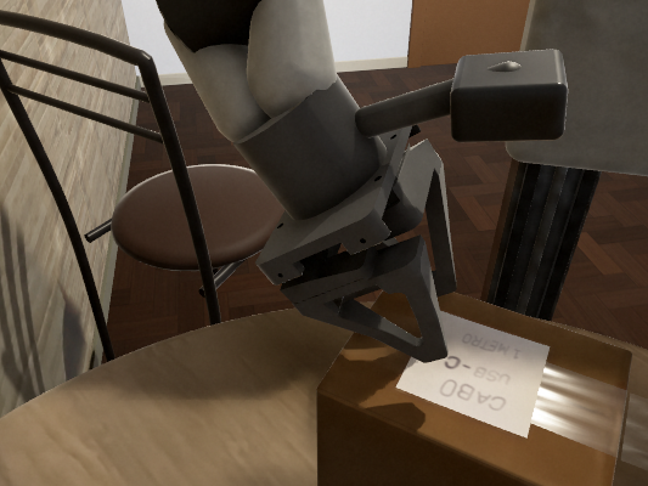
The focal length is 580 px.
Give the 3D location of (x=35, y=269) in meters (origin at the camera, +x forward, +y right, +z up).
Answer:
(1.108, -0.557, -0.050)

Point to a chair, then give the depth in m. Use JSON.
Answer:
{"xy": [241, 222], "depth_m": 1.178}

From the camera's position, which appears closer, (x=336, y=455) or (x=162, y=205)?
(x=336, y=455)

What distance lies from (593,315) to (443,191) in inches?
58.92

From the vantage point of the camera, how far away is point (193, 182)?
1.299m

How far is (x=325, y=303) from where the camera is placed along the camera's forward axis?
0.266m

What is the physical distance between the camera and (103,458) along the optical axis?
418 mm

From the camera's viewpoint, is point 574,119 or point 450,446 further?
point 574,119

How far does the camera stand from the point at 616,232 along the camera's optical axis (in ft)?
6.304

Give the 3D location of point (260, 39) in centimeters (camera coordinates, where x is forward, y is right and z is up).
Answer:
(23.9, -2.6, 8.4)

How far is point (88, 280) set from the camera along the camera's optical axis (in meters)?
1.274

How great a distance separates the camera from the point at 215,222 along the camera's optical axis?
1175 mm

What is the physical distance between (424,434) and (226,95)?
0.617 feet

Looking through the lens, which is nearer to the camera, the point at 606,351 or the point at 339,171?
the point at 339,171

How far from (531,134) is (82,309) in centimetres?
136.8

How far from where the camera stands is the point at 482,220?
6.483 ft

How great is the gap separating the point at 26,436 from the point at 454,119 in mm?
395

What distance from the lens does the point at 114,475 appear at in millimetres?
407
